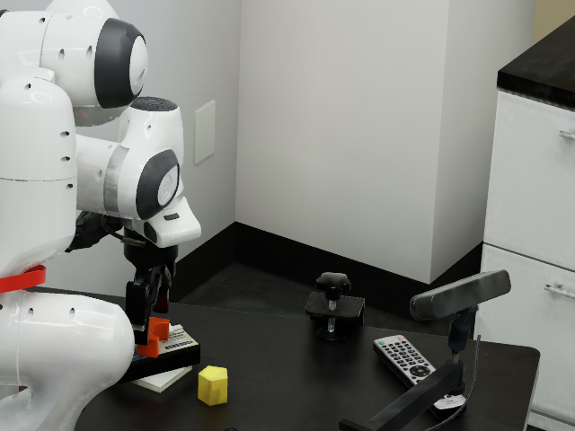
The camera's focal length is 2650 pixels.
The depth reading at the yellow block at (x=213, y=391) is 3.60 m.
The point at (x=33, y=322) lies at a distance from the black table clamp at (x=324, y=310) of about 0.82 m.
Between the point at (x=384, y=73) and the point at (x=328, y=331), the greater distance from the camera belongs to the point at (x=384, y=73).
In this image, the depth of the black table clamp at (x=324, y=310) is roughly 3.77 m.
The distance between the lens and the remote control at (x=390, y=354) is 3.71 m.
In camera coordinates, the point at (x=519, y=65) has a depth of 4.92 m.
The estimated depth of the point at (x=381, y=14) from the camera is 5.27 m.
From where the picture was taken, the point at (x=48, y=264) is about 5.08 m away.
